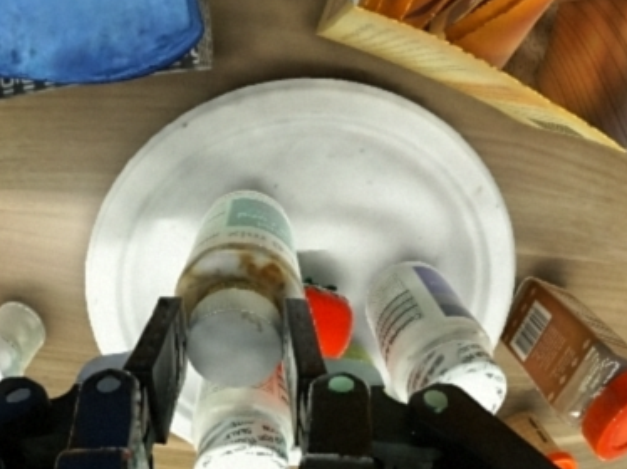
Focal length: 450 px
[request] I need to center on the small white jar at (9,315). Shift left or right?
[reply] left
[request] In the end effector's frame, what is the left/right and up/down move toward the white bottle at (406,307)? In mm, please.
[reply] 70 millimetres right, 22 millimetres down
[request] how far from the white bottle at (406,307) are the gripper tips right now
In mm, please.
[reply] about 90 millimetres
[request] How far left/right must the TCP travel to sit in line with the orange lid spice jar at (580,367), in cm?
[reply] 15.3 centimetres right
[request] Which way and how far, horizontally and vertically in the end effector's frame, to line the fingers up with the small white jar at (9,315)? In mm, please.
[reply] 130 millimetres left, 45 millimetres down
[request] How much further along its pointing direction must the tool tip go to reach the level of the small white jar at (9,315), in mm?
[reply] about 79 millimetres
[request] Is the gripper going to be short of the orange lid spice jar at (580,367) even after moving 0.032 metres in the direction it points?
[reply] no
